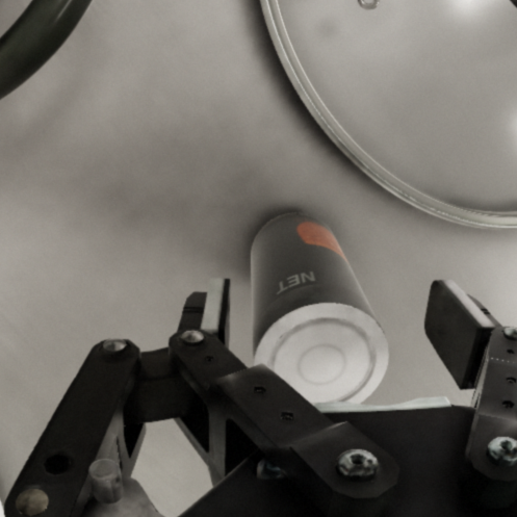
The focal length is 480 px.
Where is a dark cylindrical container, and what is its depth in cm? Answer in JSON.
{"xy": [282, 243], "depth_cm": 18.0}
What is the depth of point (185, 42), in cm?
19.5
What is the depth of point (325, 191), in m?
0.213
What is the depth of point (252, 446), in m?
0.094
